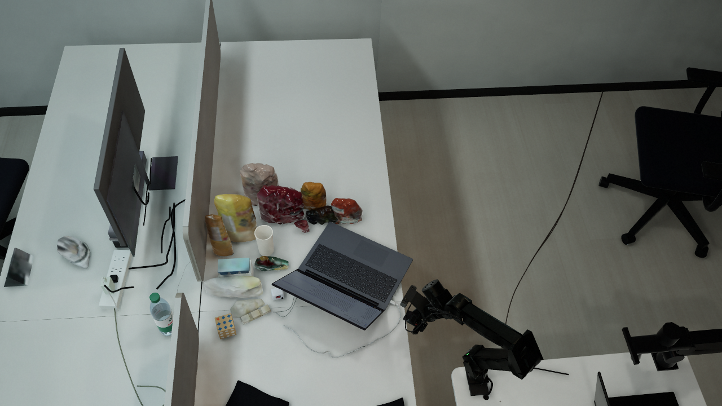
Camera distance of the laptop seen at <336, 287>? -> approx. 2.37 m
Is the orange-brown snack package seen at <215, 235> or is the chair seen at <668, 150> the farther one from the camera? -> the chair
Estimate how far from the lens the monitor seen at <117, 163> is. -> approx. 2.18 m
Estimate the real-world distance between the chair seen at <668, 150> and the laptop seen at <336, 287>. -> approx. 1.80 m
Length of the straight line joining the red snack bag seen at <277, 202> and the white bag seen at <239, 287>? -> approx. 0.34 m
